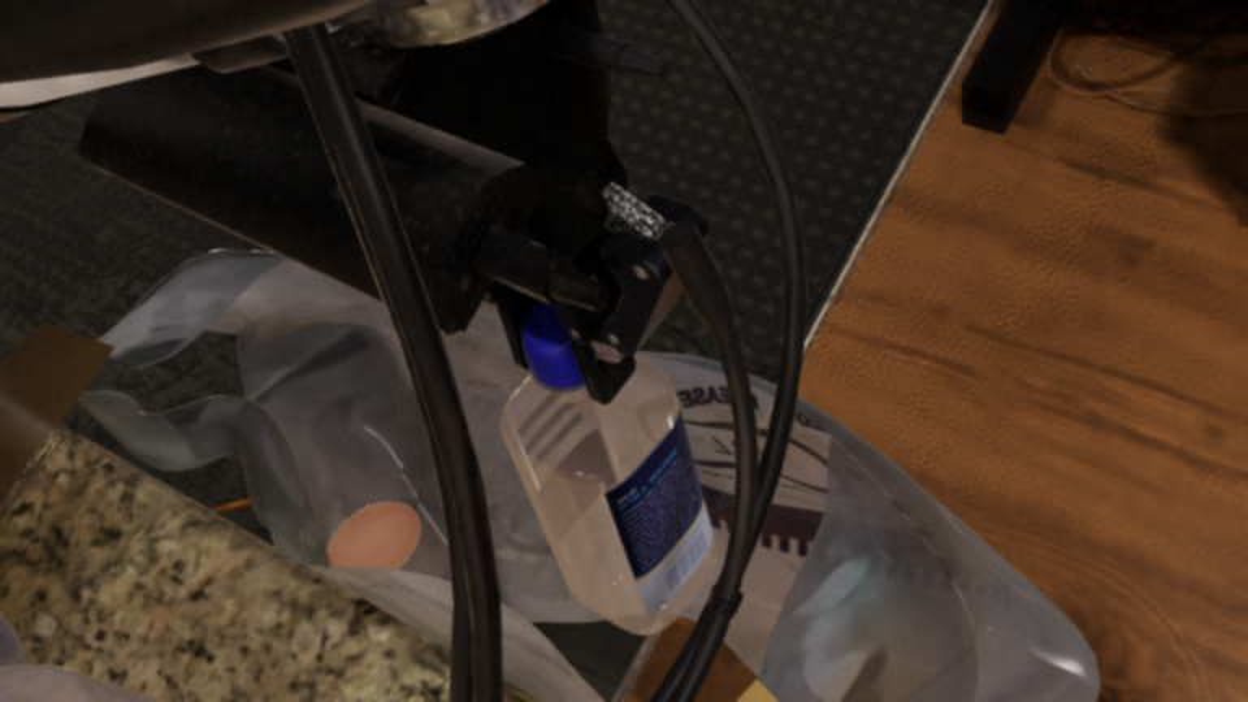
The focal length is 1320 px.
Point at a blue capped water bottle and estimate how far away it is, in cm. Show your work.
Position in the image: (634, 502)
Edge pixels: (538, 518), (695, 469)
Size in the image = √((695 − 538)² + (518 − 469)²) = 164 px
Physical size ≈ 7.0 cm
Depth = focal length × physical size / size in the image = 1320 × 7.0 / 164 = 56.3 cm
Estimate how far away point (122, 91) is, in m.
0.357
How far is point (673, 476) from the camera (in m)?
0.541
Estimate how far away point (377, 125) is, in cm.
32.5
